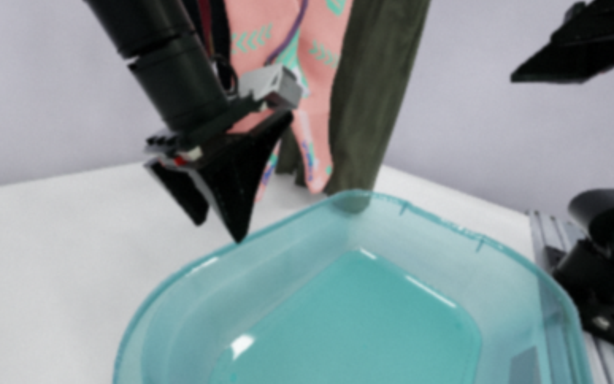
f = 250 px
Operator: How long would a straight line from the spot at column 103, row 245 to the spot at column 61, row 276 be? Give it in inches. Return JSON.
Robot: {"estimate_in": 2.2}
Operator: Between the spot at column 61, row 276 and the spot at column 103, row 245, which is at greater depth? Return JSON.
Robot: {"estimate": "spot at column 103, row 245"}
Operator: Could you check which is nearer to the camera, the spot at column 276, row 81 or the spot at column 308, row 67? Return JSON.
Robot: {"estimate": "spot at column 276, row 81"}
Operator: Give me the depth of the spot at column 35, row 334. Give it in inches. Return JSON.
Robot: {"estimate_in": 8.4}
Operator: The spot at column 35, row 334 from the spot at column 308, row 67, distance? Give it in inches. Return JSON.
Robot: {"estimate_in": 16.0}
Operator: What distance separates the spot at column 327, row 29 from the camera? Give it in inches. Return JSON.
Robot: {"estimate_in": 12.5}
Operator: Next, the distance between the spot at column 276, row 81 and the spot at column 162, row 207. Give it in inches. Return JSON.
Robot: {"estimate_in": 12.2}
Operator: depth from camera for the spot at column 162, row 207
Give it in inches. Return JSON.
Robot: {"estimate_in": 16.0}
